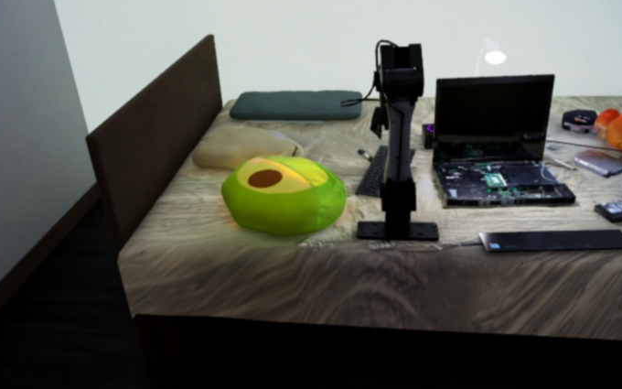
What depth does the camera see the black palm rest panel @ x=576, y=243 at?
Answer: 1.26m
What depth does the camera see the dark teal-grey cushion @ x=247, y=102 at?
Answer: 2.09m
What depth does the camera see the green avocado plush @ x=291, y=193 at?
Answer: 1.34m
What depth does the camera see pixel x=144, y=191 at?
Answer: 1.51m
What depth does the camera see pixel x=353, y=335 at?
Answer: 1.69m
What depth does the camera see pixel x=325, y=199 at?
Answer: 1.34m
Give me the depth of pixel x=536, y=175.
Answer: 1.54m
Depth to pixel x=72, y=206, please.
Answer: 2.33m
